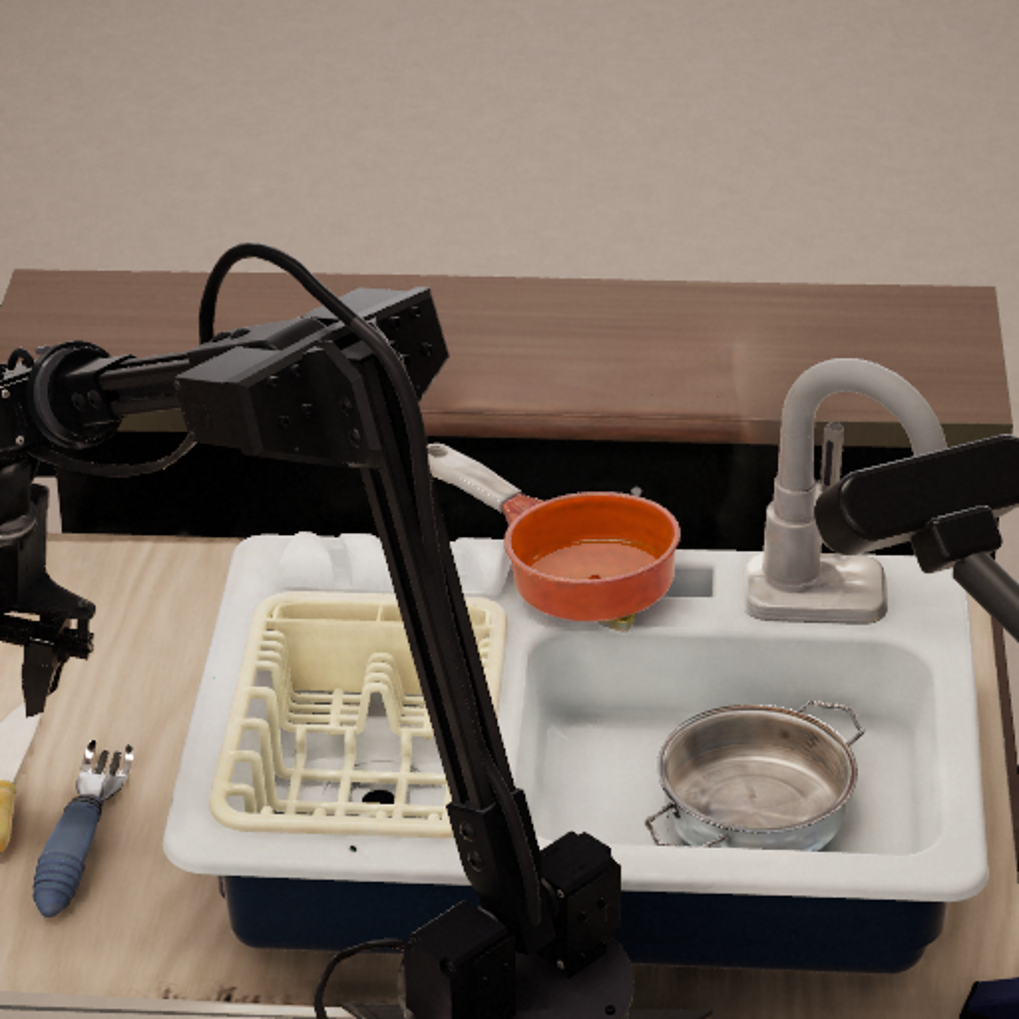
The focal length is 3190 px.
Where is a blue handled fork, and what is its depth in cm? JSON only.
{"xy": [70, 834], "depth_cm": 162.4}
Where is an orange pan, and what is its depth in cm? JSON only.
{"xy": [568, 536], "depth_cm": 171.3}
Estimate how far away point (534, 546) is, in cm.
170.2
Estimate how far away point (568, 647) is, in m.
1.663
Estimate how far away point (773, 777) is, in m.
1.642
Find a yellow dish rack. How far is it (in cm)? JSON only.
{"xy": [377, 655], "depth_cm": 164.7}
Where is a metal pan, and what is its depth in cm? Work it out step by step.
Location: (799, 781)
Edge pixels: (657, 770), (857, 778)
Size in the image = √((857 − 657)² + (778 − 770)²) = 200 px
Actual size ≈ 10.0 cm
Depth = focal length × actual size / size in the image = 3190 × 10.0 / 200 = 159.5 cm
